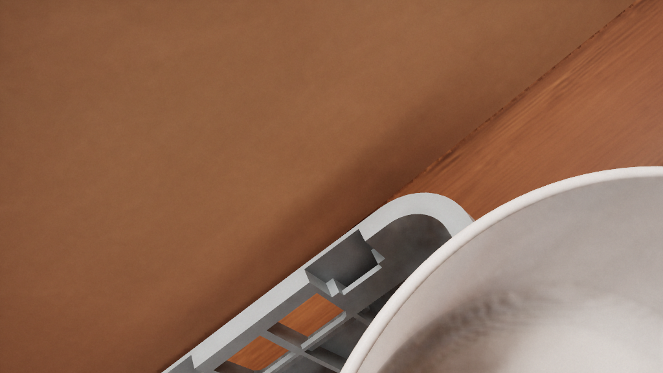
Operator: What's the distance to pixel [170, 92] from the camera position?
Robot: The camera is 12.2 inches from pixel [170, 92].
Operator: Please tell me the depth of pixel [629, 158] as seen from the camera.
Robot: Roughly 13.4 inches.
Operator: Guess how far pixel [1, 372] is from the lens.
Robot: The camera is 15.4 inches from pixel [1, 372].
Operator: Can you tell how far pixel [237, 158] is from the camera?
Robot: Close to 13.7 inches.
Operator: Nearer to camera: pixel [274, 214], or pixel [437, 322]?
Robot: Pixel [437, 322] is closest.
Operator: From the viewpoint of this shot, is pixel [425, 215] under 16 inches away?
Robot: yes
